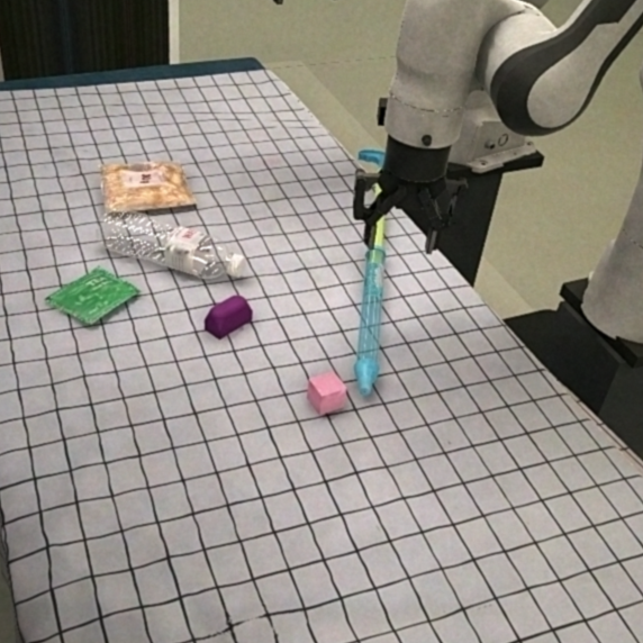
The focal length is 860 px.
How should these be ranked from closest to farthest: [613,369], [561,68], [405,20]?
1. [561,68]
2. [405,20]
3. [613,369]

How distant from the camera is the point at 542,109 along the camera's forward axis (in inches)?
33.56

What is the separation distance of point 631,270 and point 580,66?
1.283ft

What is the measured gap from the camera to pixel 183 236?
3.983 ft

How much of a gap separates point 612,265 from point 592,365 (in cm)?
15.1

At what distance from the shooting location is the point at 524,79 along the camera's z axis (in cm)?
84.2

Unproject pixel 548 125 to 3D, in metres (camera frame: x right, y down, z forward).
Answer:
(0.229, -0.199, 0.868)

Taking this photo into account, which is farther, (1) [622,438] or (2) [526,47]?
(1) [622,438]

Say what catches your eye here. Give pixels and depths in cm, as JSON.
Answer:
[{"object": "clear plastic water bottle", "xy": [118, 238], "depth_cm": 123.2}, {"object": "pink cube", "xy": [323, 394], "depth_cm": 103.2}, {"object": "green packet", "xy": [89, 298], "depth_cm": 116.4}, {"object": "blue toy", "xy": [367, 365], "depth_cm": 108.1}, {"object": "purple toy block", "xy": [220, 320], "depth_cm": 112.4}]

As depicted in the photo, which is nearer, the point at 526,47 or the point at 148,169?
the point at 526,47

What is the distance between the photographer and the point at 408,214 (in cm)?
164.4

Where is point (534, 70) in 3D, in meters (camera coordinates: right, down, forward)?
(0.208, -0.245, 0.837)

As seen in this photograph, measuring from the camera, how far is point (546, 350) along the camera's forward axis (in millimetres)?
1329

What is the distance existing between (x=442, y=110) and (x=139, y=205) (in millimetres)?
581

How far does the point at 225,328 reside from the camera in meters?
1.134

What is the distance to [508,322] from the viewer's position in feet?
6.668

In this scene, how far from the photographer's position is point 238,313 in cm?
114.3

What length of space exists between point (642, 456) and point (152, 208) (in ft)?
3.585
